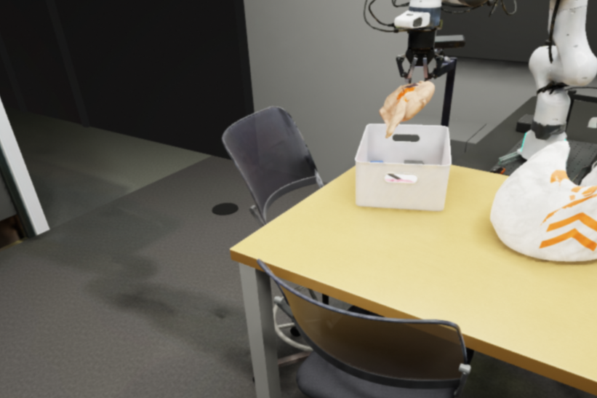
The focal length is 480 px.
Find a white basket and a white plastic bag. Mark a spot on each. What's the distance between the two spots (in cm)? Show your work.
White basket: pixel (373, 145), depth ≈ 180.1 cm
White plastic bag: pixel (568, 216), depth ≈ 119.7 cm
Difference in the image plane ≈ 52.8 cm
Depth difference = 180.1 - 119.7 = 60.4 cm
Distance = sqrt(difference in the image plane^2 + depth difference^2) = sqrt(52.8^2 + 60.4^2) = 80.2 cm
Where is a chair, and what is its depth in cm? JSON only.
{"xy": [371, 348], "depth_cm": 106.4}
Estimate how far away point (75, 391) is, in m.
2.267
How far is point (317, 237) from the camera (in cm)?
139.9
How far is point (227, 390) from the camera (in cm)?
225.1
